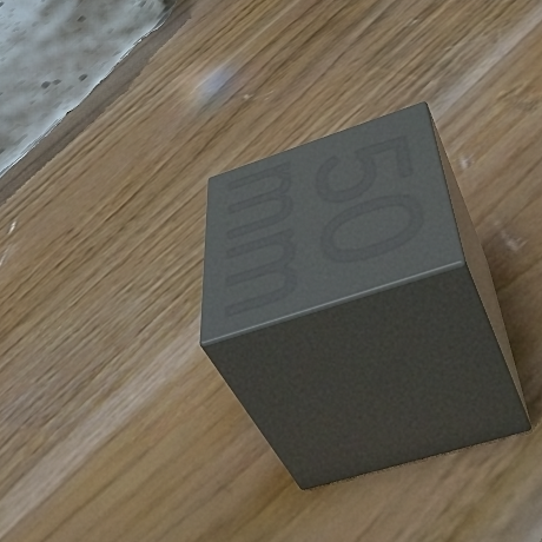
* **pixel <197, 151> depth estimate:** 0.333 metres.
* **depth at pixel <39, 496>:** 0.250 metres.
* **d(the dark grey cube at <328, 266>, the aluminum foil at <5, 33>):** 0.340 metres.
* **camera depth of the aluminum foil at <5, 33>:** 0.474 metres.
* **point-to-point distance pixel <197, 151>–pixel <476, 110>:** 0.097 metres.
* **pixel <476, 110> vs the dark grey cube at <328, 266> closest:** The dark grey cube at <328, 266>.
* **pixel <367, 24> distance from viewpoint:** 0.347 metres.
